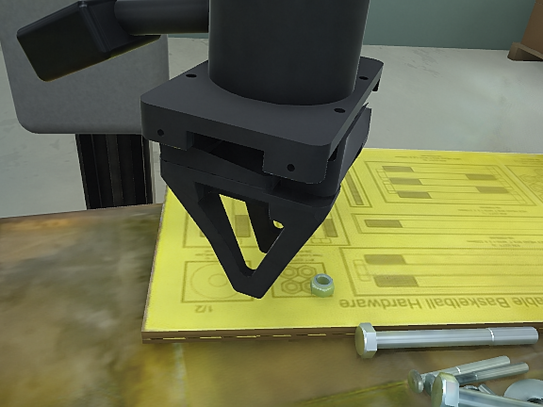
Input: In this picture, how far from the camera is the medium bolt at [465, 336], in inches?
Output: About 10.3 inches.
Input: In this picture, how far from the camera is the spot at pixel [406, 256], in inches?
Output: About 12.5 inches.
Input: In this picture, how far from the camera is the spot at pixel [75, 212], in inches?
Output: About 13.7 inches.
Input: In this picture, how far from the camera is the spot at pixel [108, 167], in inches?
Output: About 28.8 inches.
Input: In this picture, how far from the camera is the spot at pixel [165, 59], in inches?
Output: About 21.3 inches.
